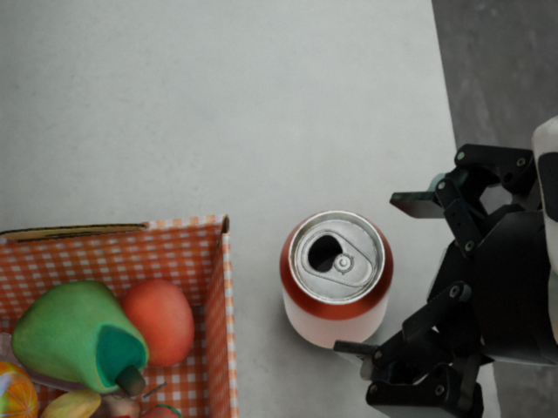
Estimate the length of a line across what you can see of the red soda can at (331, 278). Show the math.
Real span ≈ 6.4 cm
Opposite edges: (281, 287), (393, 269)
Span in pixels = sqrt((393 - 281)^2 + (287 - 269)^2) = 113 px
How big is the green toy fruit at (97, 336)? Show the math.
Real span ≈ 7.9 cm
Opposite edges: (24, 312), (149, 354)
Span in pixels = sqrt((149 - 24)^2 + (354 - 312)^2) = 132 px
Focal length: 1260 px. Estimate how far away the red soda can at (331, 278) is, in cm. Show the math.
Depth = focal length * real span / span in pixels = 1260 * 6.4 / 113 = 71.4 cm
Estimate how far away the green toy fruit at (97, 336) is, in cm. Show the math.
Depth = focal length * real span / span in pixels = 1260 * 7.9 / 132 = 75.4 cm
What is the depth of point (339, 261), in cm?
70.9
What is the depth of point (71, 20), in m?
0.886
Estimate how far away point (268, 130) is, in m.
0.857
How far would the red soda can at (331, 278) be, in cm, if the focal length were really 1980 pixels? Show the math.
Depth = focal length * real span / span in pixels = 1980 * 6.4 / 113 = 112.1 cm
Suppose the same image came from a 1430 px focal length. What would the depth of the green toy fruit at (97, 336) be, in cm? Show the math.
Depth = focal length * real span / span in pixels = 1430 * 7.9 / 132 = 85.6 cm
